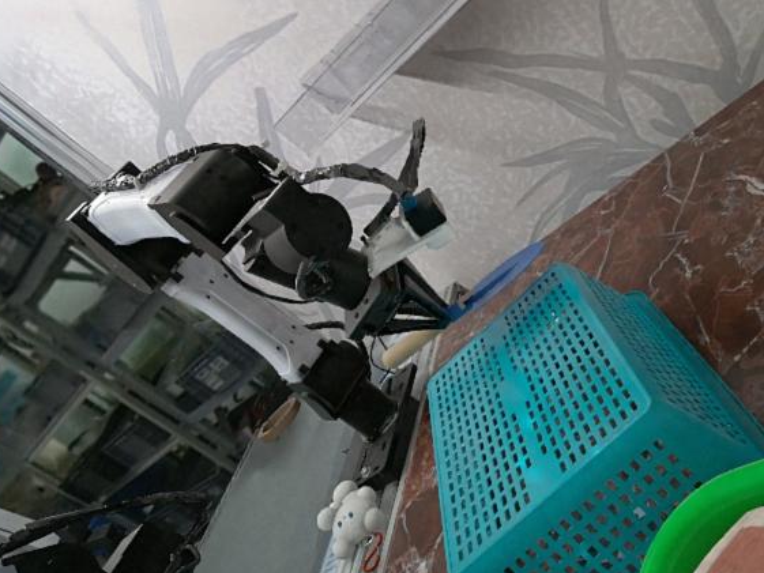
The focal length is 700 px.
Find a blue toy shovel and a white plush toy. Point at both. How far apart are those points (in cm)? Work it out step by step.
Blue toy shovel: pixel (409, 347), depth ≈ 72.3 cm
White plush toy: pixel (356, 524), depth ≈ 81.2 cm
Gap across the image ≈ 22.7 cm
Depth gap = 81.2 - 72.3 = 8.9 cm
Distance = sqrt(gap across the image^2 + depth gap^2) = sqrt(22.7^2 + 8.9^2) = 24.4 cm
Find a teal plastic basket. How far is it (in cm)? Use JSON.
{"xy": [706, 452], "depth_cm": 45.6}
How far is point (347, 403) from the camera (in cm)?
91.0
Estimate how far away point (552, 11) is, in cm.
93.1
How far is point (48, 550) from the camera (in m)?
0.578
